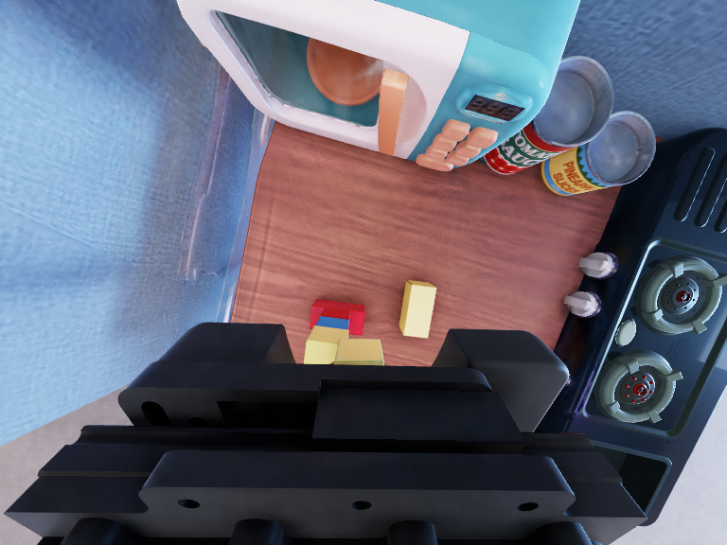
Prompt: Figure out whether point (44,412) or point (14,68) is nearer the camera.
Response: point (14,68)

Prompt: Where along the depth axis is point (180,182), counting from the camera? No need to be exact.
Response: approximately 13 in

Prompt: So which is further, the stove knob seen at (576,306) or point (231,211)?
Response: point (231,211)

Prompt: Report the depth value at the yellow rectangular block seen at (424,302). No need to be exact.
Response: approximately 10 in

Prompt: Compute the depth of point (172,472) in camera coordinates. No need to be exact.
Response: approximately 1 in

